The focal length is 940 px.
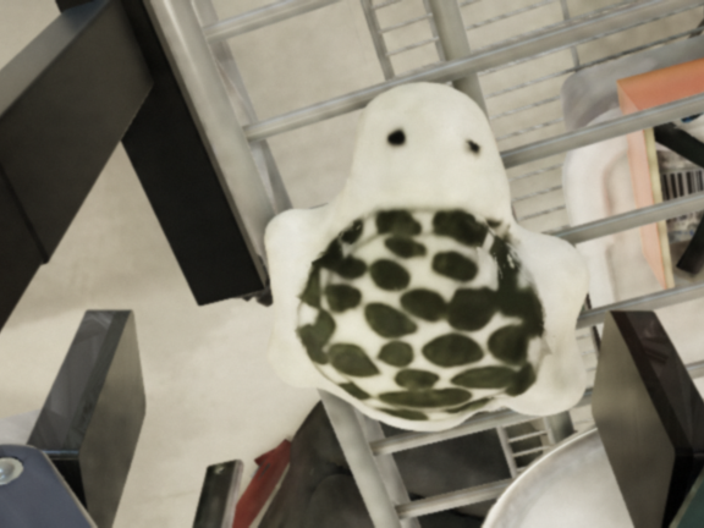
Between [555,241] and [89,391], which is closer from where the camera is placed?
[89,391]

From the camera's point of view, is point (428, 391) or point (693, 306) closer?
point (428, 391)

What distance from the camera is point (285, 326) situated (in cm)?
17.1

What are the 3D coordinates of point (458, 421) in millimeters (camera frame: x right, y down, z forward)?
(20, 30, 178)

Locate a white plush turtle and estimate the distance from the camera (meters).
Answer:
(494,330), 0.162 meters

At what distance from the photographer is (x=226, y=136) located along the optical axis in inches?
6.70

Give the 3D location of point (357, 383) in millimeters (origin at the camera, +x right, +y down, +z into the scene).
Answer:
(1, 22, 173)

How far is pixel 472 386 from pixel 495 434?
2.925 ft

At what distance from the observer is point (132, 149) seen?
83.9cm

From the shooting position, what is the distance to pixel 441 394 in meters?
0.169

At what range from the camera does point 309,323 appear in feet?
0.551

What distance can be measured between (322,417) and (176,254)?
28.1cm

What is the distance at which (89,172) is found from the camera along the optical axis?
0.621m

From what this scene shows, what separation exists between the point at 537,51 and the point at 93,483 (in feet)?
0.343

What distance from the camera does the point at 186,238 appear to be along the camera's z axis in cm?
88.3

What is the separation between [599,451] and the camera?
8.20 inches

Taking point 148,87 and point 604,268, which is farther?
point 148,87
